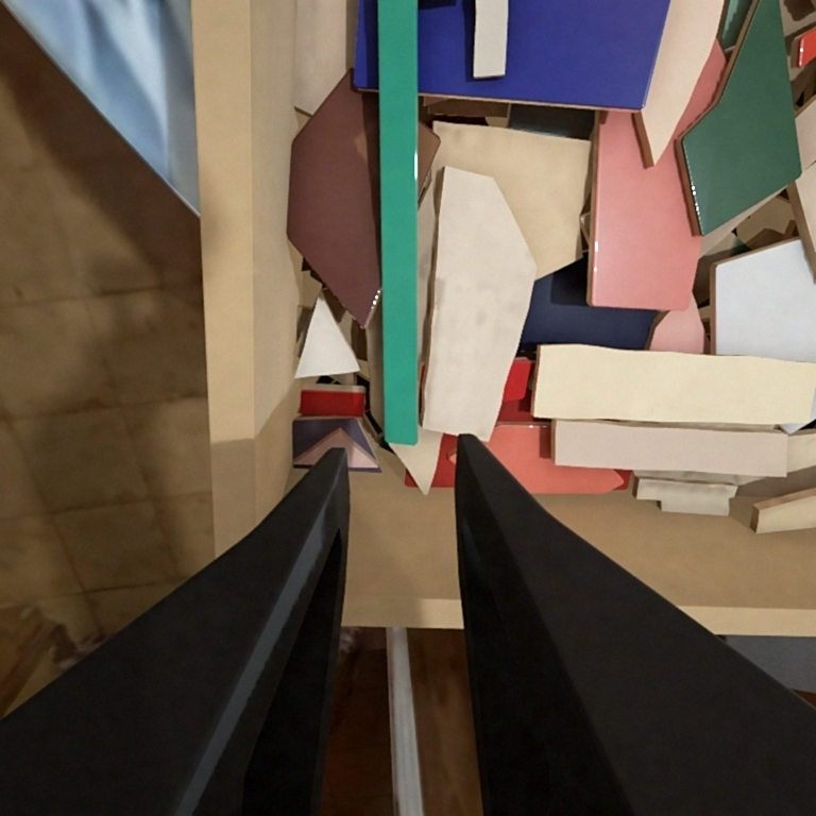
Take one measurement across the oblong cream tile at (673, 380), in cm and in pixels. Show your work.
Actual size ≈ 2.1 cm
Edges: (672, 421), (674, 351)
Size in the image = sqrt((674 - 672)^2 + (421 - 351)^2) = 70 px
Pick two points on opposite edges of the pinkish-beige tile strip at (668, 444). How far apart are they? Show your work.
Actual size ≈ 1.5 cm
Edges: (667, 470), (670, 423)
Size in the image = sqrt((670 - 667)^2 + (470 - 423)^2) = 47 px
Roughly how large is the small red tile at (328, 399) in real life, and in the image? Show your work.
Actual size ≈ 2.0 cm
Edges: (300, 398), (365, 402)
Size in the image = sqrt((365 - 300)^2 + (402 - 398)^2) = 65 px
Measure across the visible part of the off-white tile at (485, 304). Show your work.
Actual size ≈ 2.7 cm
Edges: (431, 300), (527, 308)
Size in the image = sqrt((527 - 431)^2 + (308 - 300)^2) = 96 px
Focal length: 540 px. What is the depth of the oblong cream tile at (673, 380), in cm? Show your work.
Distance = focal length * actual size / size in the image = 540 * 2.1 / 70 = 16.2 cm
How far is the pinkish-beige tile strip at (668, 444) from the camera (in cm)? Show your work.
Distance = focal length * actual size / size in the image = 540 * 1.5 / 47 = 17.2 cm
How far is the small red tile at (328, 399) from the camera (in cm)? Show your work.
Distance = focal length * actual size / size in the image = 540 * 2.0 / 65 = 16.6 cm
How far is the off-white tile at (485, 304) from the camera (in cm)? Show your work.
Distance = focal length * actual size / size in the image = 540 * 2.7 / 96 = 15.2 cm
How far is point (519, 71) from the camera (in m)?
0.122
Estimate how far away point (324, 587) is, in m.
0.089
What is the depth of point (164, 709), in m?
0.040
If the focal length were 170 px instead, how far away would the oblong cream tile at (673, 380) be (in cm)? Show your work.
Distance = focal length * actual size / size in the image = 170 * 2.1 / 70 = 5.1 cm
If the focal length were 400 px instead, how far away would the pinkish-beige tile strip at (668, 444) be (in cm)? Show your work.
Distance = focal length * actual size / size in the image = 400 * 1.5 / 47 = 12.8 cm
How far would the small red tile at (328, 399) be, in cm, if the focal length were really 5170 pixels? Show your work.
Distance = focal length * actual size / size in the image = 5170 * 2.0 / 65 = 159.1 cm
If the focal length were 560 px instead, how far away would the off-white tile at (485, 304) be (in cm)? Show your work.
Distance = focal length * actual size / size in the image = 560 * 2.7 / 96 = 15.8 cm
